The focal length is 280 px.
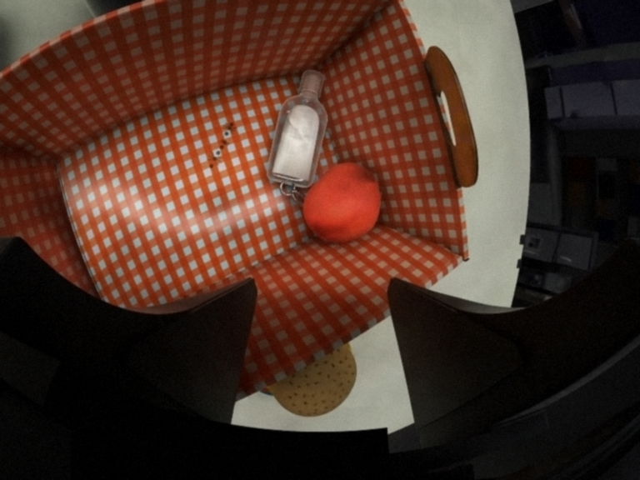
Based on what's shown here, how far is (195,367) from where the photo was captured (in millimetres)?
65

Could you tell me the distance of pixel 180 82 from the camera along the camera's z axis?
0.13 m

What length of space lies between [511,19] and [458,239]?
1.915 ft

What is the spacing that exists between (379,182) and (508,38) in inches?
19.18

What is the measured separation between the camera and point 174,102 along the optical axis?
153mm

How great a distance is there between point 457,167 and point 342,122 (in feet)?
0.30

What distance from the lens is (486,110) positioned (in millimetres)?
311

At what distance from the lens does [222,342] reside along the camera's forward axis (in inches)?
3.39

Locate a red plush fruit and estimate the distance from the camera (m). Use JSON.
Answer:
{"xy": [330, 207], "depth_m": 0.159}

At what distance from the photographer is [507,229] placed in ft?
1.21

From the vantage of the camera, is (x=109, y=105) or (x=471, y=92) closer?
(x=109, y=105)

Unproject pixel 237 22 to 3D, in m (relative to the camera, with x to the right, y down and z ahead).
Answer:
(-0.041, -0.109, 0.104)

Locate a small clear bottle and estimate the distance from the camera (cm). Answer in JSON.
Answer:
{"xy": [307, 129], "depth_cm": 18.0}

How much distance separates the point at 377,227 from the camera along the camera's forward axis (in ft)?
0.68

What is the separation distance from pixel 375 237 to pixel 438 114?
97 mm

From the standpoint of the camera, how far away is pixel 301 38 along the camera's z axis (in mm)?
139

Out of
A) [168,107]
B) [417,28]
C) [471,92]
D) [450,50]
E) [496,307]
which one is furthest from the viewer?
[471,92]

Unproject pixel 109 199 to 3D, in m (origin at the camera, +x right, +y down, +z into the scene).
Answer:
(-0.139, -0.027, 0.145)

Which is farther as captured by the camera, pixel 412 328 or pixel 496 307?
pixel 412 328
